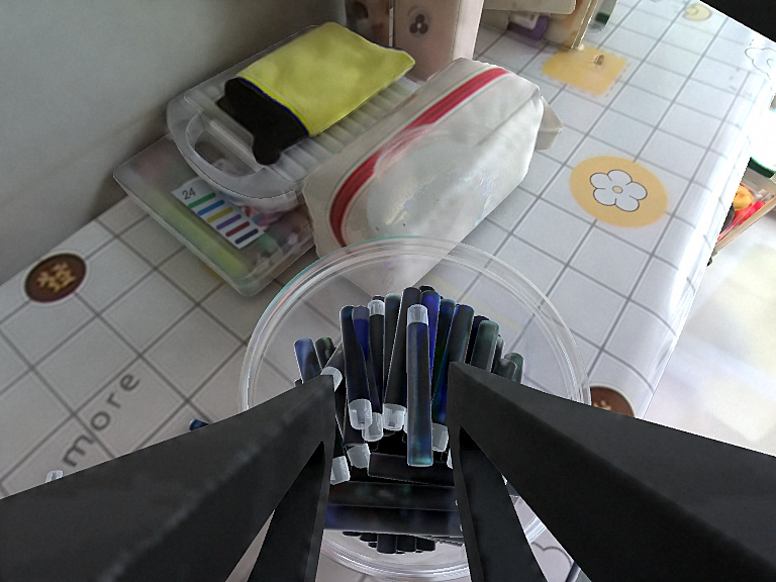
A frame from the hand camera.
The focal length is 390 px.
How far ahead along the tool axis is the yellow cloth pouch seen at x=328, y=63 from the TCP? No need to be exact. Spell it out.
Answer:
Twenty-seven centimetres.
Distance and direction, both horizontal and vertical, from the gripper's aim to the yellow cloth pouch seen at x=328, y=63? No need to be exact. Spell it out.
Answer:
Five centimetres left and twelve centimetres up.
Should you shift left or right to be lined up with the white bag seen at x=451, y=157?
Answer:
Right.
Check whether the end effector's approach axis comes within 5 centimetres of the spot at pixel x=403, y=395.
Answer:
Yes.
